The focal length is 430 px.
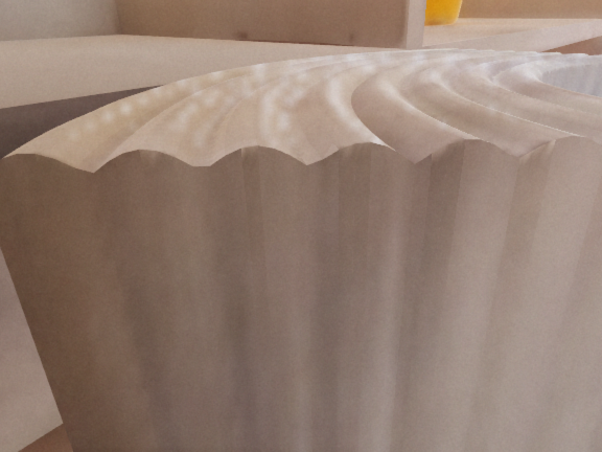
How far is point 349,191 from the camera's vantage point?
0.03 metres

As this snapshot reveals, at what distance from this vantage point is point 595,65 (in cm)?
9.3

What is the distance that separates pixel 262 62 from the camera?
162 millimetres

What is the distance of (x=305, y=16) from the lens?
233 mm

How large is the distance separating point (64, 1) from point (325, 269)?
1.272 ft

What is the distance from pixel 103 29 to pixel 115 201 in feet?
1.29

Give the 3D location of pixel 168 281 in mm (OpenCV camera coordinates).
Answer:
(-9, 4, 29)

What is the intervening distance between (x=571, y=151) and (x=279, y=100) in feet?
0.09

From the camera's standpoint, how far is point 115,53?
0.20 metres

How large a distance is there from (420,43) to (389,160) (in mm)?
208

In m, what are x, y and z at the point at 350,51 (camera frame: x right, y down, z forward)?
(0.022, -0.078, 0.193)

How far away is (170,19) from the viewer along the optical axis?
1.028 ft

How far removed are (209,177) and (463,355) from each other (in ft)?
0.08

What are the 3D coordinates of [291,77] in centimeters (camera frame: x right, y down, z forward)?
(-0.1, -2.1, 6.2)

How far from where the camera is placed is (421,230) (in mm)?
29

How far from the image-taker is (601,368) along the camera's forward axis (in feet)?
0.12

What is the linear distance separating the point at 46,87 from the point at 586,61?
133 mm

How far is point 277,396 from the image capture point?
3.4 cm
